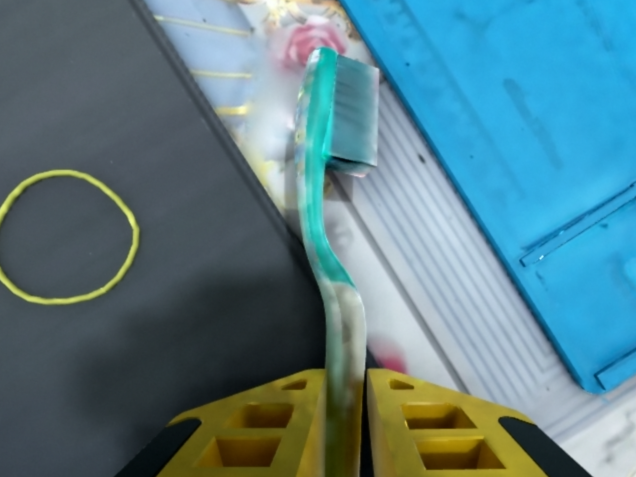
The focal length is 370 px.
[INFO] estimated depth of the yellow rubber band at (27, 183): 12.8 cm
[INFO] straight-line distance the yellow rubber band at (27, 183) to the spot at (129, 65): 5.1 cm
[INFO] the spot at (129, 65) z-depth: 13.5 cm
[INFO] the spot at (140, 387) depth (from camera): 11.5 cm
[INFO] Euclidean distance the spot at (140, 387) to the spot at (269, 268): 5.5 cm
